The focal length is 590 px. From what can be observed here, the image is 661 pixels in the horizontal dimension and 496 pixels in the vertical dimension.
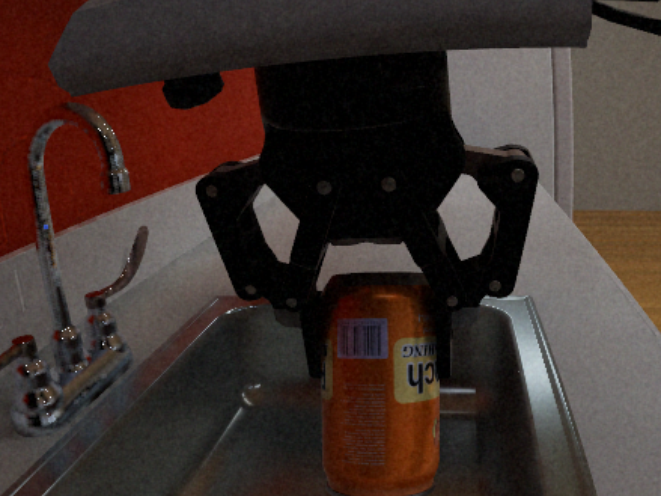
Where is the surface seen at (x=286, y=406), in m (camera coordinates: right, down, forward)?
(-0.048, 0.177, 0.642)

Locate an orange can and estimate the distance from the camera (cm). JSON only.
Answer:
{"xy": [390, 433], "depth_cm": 24.3}

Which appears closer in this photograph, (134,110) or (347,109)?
(347,109)

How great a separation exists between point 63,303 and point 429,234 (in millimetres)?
333

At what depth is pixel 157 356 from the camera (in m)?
0.52

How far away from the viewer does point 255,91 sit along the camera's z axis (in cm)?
129.9

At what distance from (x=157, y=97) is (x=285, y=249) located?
304 millimetres

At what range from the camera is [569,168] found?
5.369 feet

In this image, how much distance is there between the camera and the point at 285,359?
25.91 inches

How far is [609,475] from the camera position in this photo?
12.13 inches

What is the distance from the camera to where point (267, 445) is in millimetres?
570

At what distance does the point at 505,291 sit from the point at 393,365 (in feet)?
0.18

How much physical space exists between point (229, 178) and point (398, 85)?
11.4cm

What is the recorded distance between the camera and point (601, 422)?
1.195 feet

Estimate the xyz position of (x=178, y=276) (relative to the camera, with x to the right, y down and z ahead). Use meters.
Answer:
(-0.206, 0.038, 0.779)

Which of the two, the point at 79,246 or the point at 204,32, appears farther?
the point at 79,246

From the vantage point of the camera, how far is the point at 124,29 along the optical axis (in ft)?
0.43

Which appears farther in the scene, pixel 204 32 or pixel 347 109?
pixel 347 109
